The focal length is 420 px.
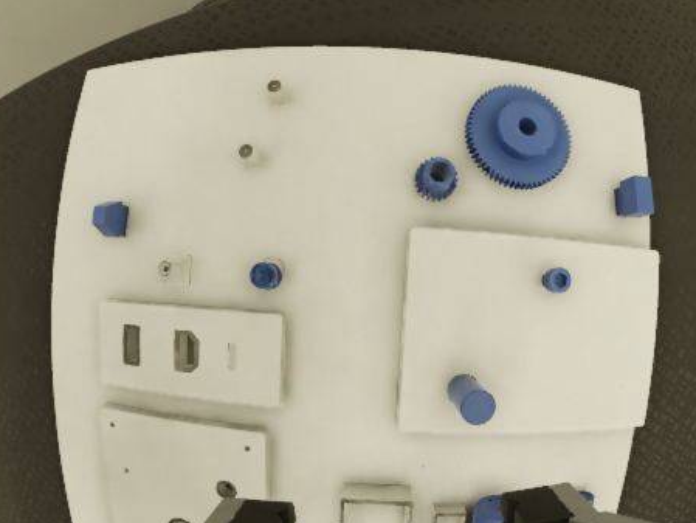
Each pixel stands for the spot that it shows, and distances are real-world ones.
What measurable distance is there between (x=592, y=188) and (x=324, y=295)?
0.17 metres

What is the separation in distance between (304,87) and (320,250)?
9.7 cm

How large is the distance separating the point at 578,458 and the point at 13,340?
0.40 metres

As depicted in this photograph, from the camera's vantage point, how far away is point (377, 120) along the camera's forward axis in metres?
0.23

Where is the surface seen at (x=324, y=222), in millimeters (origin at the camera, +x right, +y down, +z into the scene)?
(-13, -21, 228)

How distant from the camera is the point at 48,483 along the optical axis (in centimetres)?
23.7

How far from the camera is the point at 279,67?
237 mm

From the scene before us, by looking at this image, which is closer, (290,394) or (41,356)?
(290,394)

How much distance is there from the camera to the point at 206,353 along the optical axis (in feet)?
0.72

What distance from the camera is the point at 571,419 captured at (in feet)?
0.65

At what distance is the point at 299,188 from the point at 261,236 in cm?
3.4

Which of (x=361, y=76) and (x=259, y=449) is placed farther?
(x=361, y=76)

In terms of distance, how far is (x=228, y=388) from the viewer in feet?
0.71

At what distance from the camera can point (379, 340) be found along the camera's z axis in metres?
0.22

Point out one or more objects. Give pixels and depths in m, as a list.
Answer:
- small blue block (109,218): 0.215 m
- blue peg (461,387): 0.184 m

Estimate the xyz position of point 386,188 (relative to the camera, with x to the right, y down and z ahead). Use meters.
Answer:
(0.021, -0.040, 0.228)

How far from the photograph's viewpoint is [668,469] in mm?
208
